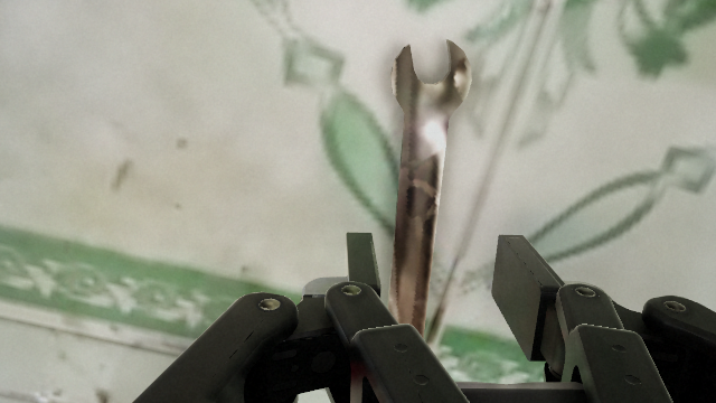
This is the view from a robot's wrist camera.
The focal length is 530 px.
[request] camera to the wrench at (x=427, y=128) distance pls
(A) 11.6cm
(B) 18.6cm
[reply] (B) 18.6cm
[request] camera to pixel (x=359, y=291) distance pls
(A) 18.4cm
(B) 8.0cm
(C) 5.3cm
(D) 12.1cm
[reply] (D) 12.1cm
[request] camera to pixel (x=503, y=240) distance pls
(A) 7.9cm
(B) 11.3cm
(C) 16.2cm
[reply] (C) 16.2cm
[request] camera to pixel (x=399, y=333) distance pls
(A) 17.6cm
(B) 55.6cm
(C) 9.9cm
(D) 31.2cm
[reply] (C) 9.9cm
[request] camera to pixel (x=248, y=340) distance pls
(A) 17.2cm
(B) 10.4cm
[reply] (B) 10.4cm
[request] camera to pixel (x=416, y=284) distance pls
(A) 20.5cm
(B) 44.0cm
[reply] (A) 20.5cm
